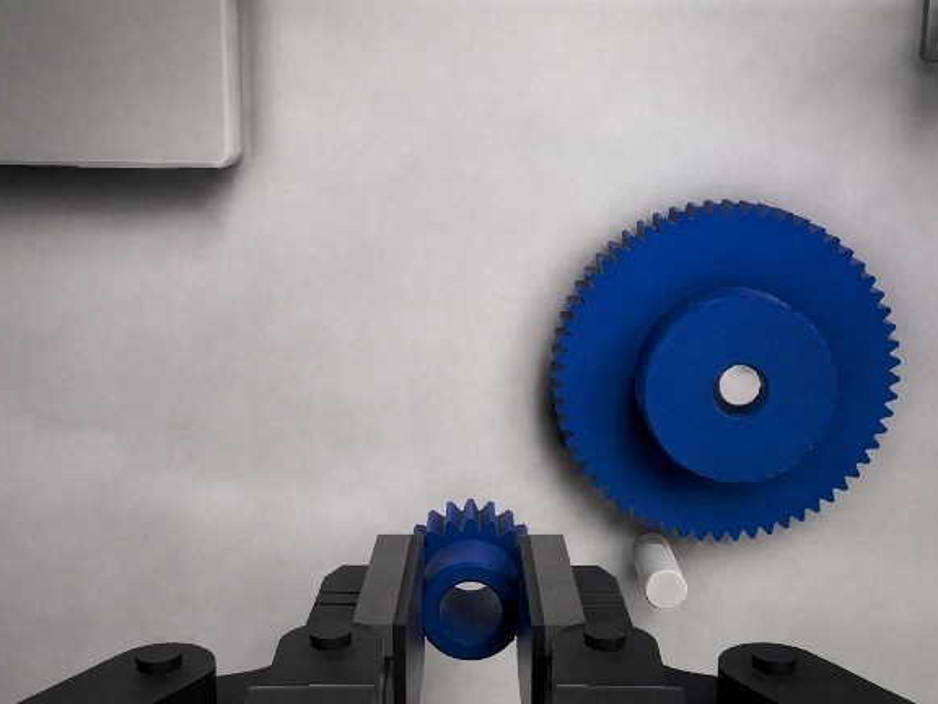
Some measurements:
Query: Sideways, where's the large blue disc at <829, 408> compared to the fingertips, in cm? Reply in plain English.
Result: The horizontal offset in the image from the tool tip to the large blue disc at <829, 408> is 6.2 cm right.
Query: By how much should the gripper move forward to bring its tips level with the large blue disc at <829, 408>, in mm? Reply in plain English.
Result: For the fingertips to be even with the large blue disc at <829, 408>, the arm must advance 34 mm.
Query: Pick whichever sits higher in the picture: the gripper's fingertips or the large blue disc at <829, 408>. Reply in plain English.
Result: The large blue disc at <829, 408> is higher in the picture.
